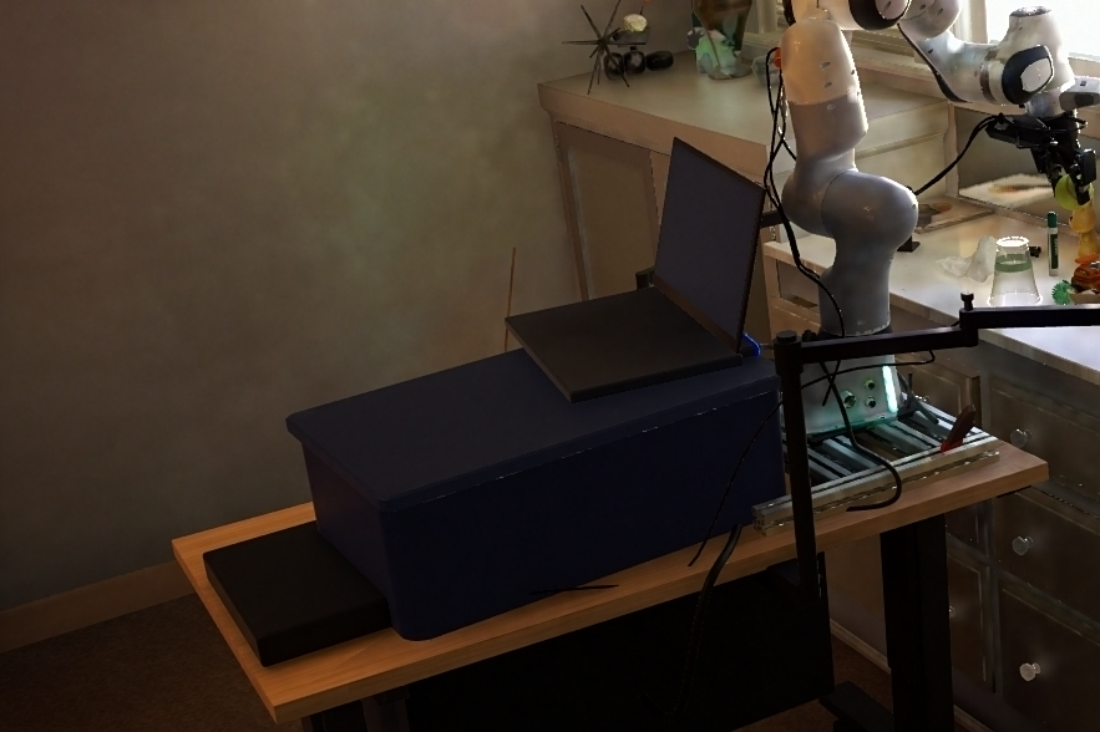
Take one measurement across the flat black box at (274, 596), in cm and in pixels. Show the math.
True span ≈ 18.7 cm
Edges: (228, 612), (358, 570)
Span in the image = √((358 - 228)² + (612 - 570)²) = 137 px
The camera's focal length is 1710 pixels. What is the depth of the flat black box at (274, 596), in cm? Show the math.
Distance = focal length × true span / span in the image = 1710 × 18.7 / 137 = 233.4 cm
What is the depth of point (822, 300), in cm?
270.2
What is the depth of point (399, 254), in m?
4.333
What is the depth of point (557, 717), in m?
2.537
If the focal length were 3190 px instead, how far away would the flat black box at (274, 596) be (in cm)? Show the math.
Distance = focal length × true span / span in the image = 3190 × 18.7 / 137 = 435.4 cm
